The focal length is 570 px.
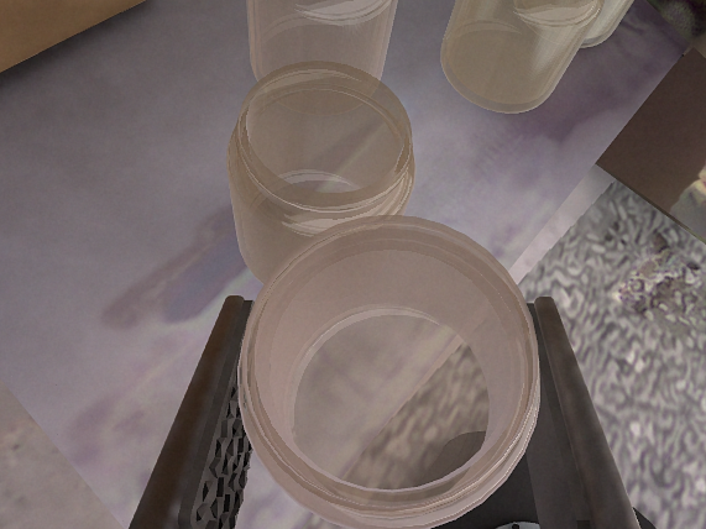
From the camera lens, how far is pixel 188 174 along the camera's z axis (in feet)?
0.786

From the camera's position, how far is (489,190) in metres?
0.253

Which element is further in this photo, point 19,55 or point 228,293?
point 19,55

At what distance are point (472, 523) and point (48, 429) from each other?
30.78 inches

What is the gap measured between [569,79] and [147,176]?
0.209 m

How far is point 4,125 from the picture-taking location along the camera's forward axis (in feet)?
0.788

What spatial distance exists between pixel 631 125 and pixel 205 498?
1.299 metres

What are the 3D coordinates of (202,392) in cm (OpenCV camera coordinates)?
(-2.7, 2.3, 10.7)

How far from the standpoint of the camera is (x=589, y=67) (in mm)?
293

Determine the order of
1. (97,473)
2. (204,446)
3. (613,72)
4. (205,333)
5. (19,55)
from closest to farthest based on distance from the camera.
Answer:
(204,446)
(97,473)
(205,333)
(19,55)
(613,72)

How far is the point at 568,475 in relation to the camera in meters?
0.091

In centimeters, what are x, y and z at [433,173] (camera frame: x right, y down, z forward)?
(3.6, -4.1, 25.3)

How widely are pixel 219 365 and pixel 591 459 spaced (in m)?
0.069

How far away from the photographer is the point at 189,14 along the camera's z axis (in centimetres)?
27.5

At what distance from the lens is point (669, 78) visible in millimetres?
1215

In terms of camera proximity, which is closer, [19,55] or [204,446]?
[204,446]

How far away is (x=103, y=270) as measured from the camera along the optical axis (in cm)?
21.9
